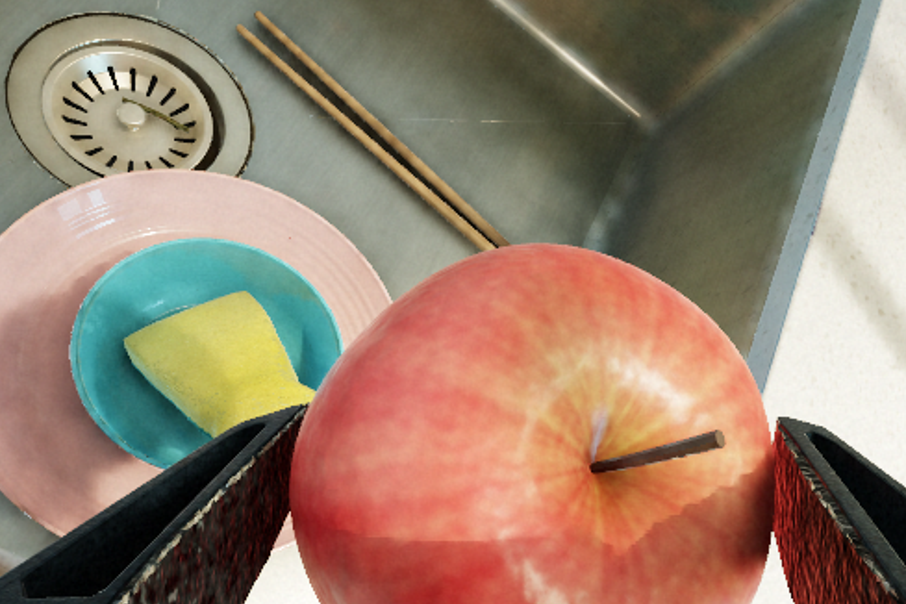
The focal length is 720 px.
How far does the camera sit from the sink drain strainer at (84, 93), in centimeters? 38.8 centimeters
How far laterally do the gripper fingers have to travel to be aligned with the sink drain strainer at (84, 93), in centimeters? left: 25.1 centimeters
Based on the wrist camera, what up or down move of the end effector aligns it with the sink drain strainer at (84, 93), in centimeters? up: 3.5 centimeters
